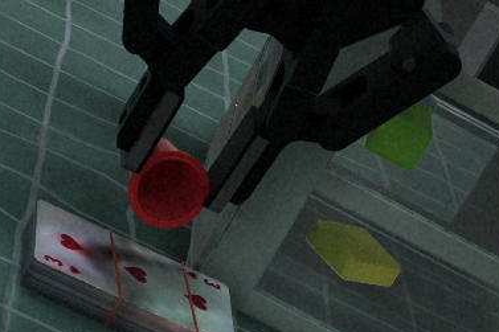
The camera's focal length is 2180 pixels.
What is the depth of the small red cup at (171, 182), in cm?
78.8
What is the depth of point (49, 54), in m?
1.041
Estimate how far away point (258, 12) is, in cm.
76.3
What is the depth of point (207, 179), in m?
0.805
